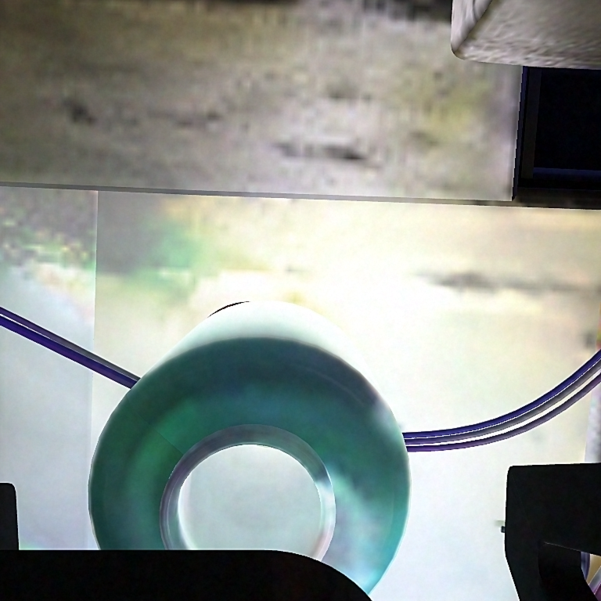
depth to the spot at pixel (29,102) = 16.7 cm
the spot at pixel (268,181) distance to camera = 17.0 cm
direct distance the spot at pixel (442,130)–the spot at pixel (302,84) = 3.6 cm
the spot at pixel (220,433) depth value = 10.5 cm
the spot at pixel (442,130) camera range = 16.9 cm
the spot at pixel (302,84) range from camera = 16.7 cm
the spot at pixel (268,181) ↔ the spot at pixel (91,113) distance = 4.6 cm
